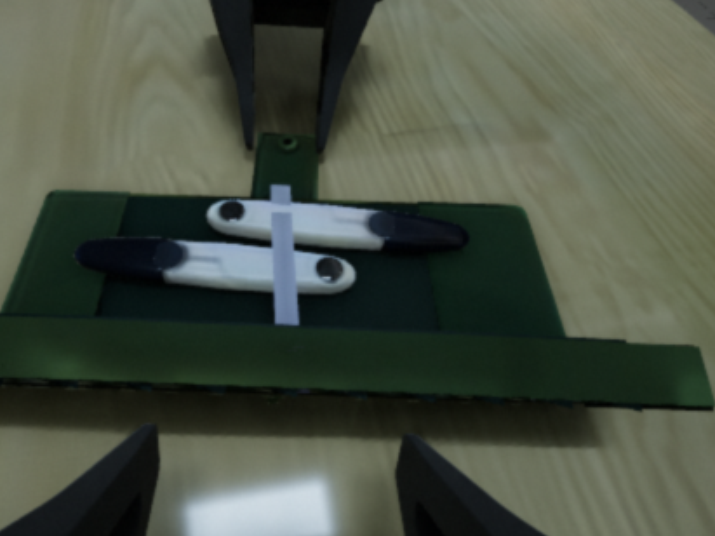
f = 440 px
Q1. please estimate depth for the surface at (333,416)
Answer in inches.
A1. approximately 6in

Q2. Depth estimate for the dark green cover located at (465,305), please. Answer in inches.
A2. approximately 8in

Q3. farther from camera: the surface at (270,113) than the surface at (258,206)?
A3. yes

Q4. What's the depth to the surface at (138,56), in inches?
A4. approximately 10in

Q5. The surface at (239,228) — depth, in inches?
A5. approximately 7in

